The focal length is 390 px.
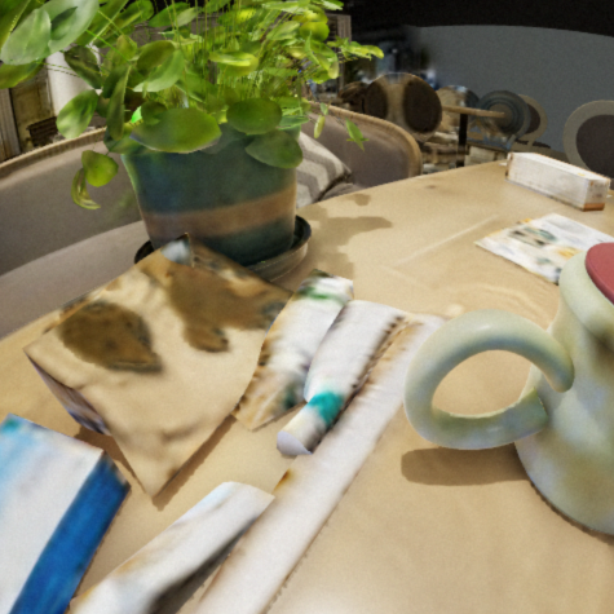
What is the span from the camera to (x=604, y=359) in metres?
0.09

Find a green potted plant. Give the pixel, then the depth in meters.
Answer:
[220, 197], 0.251 meters

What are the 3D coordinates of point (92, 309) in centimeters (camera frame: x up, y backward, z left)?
(0.1, -18.2, 11.3)

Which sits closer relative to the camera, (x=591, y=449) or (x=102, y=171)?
(x=591, y=449)

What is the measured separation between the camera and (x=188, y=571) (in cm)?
10.3

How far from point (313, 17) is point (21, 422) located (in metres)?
0.30

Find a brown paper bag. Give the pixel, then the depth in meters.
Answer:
(164, 393), 0.164 meters

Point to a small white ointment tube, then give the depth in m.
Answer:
(166, 560), 0.103 m

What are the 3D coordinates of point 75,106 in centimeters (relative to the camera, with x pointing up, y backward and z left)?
(12.8, -18.9, 14.3)

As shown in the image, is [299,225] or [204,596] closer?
[204,596]

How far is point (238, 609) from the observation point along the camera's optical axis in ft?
0.31

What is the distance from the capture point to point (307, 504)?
0.13m

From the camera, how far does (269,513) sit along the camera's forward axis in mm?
128

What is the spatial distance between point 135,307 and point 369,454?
0.14 m

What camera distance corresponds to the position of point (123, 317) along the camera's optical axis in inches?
7.50

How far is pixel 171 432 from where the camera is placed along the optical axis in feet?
0.49

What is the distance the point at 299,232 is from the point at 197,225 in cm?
11.4

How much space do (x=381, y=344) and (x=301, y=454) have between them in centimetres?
8.1

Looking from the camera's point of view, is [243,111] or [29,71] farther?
[243,111]

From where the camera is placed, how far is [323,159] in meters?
1.22
